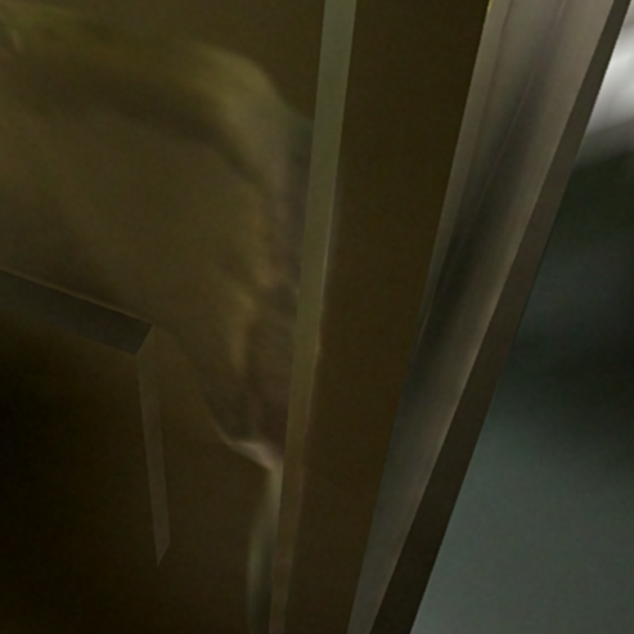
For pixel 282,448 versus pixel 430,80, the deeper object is pixel 282,448.
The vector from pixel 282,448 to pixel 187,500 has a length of 2.5in.
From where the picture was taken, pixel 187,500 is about 15.0in away.
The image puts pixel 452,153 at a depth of 8.8in.
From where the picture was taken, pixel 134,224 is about 11.0in away.
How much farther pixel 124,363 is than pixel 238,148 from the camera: 3.3in.
